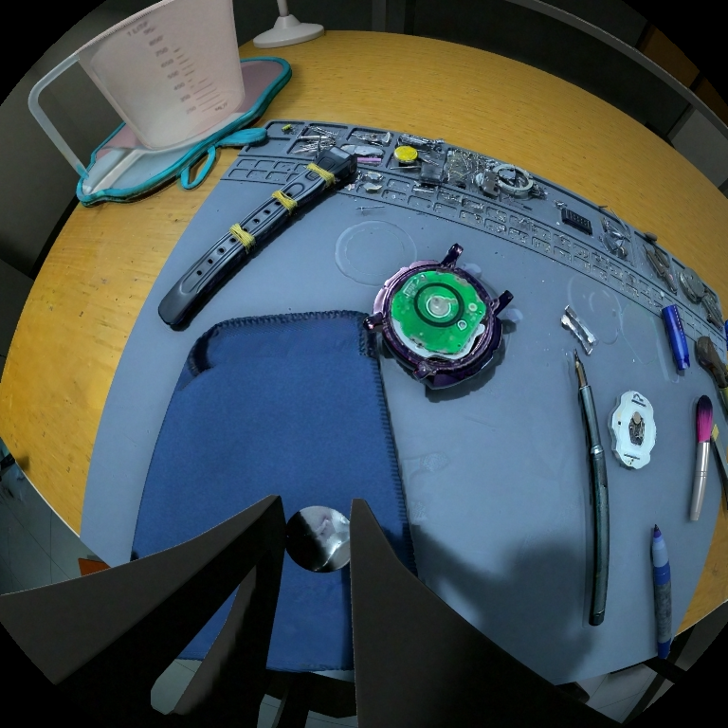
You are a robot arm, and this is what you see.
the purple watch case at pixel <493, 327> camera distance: 4.6 in
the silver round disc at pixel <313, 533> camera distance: 2.9 in
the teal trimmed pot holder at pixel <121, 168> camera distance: 6.6 in
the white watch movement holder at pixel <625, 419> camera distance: 4.6 in
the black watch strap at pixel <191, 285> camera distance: 5.2 in
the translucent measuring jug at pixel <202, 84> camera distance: 5.0 in
